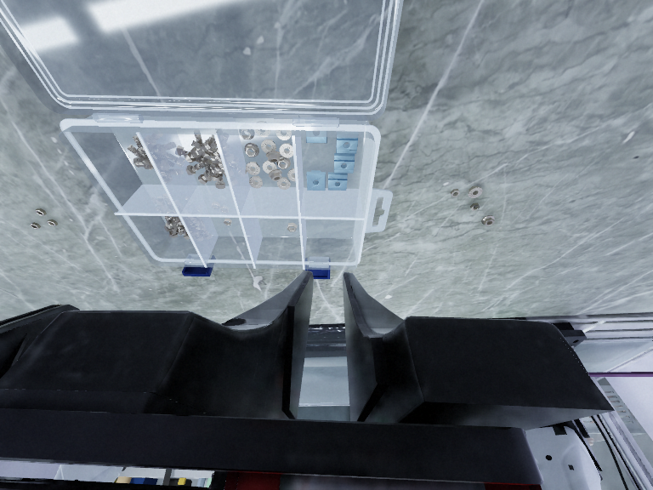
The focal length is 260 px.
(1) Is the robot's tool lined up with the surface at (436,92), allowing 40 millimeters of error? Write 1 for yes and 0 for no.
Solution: 0
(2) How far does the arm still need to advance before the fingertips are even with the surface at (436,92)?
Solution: 113 millimeters from the fingertips.
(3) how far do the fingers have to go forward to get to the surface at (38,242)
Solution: Around 97 millimeters to go.
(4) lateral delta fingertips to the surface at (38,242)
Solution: Something like 325 millimeters left.
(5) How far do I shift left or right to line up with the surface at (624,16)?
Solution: It's 164 millimeters right.
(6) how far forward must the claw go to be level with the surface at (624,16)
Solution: 117 millimeters from the fingertips.
